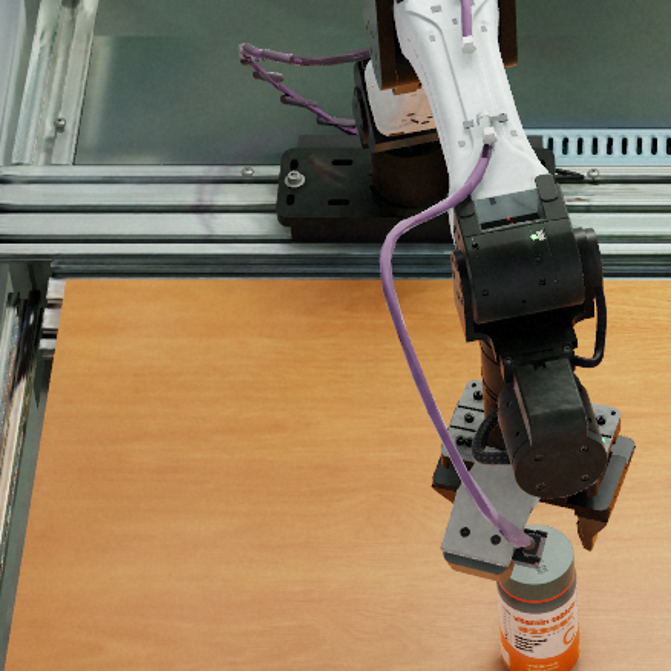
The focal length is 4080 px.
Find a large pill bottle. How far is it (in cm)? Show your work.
Position in the image: (556, 645)
Edges: (499, 629), (578, 623)
Apparent size = √((578 − 499)² + (629 − 623)²) = 79 px
Real size ≈ 5.2 cm
Distance from the camera = focal length × real size / apparent size = 4080 × 5.2 / 79 = 268.6 cm
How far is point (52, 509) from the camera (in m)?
2.825
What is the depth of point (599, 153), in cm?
305.0
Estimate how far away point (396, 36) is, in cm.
260.6
